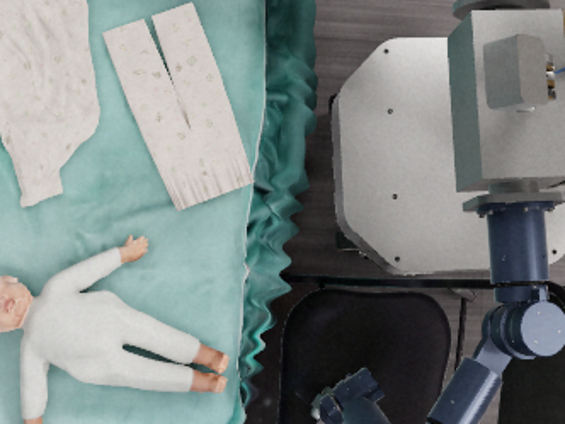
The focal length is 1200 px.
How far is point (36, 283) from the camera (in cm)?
229.0
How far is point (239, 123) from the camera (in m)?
2.43
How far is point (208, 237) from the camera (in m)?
2.35
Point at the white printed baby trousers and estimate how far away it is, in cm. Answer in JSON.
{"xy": [167, 114], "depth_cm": 237.1}
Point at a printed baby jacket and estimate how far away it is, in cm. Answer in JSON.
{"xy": [45, 53], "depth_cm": 235.2}
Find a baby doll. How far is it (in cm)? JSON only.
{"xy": [55, 332], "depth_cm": 218.6}
